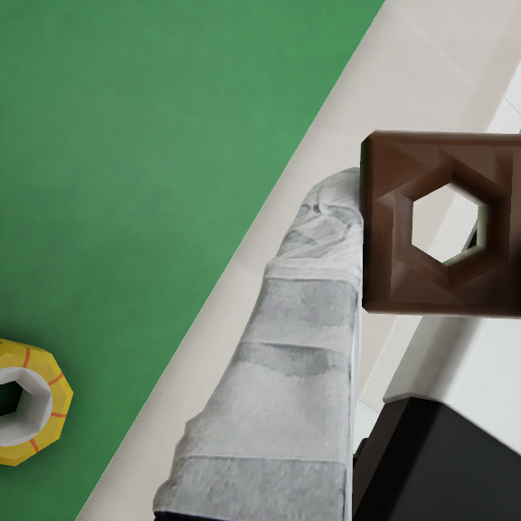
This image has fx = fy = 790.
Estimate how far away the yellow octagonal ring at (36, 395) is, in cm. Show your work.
True size ~ 2.6 cm
Edges: (36, 346), (36, 453)
Size in pixels = 453 - 346 = 107 px
Distance = focal length * true size / size in pixels = 790 * 2.6 / 107 = 19.2 cm
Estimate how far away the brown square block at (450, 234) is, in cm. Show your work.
True size ~ 2.6 cm
Edges: (447, 316), (454, 132)
Size in pixels = sqrt((454 - 447)**2 + (316 - 132)**2) = 184 px
Distance = focal length * true size / size in pixels = 790 * 2.6 / 184 = 11.2 cm
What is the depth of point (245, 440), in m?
0.075
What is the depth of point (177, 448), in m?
0.075
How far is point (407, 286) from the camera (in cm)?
11.0
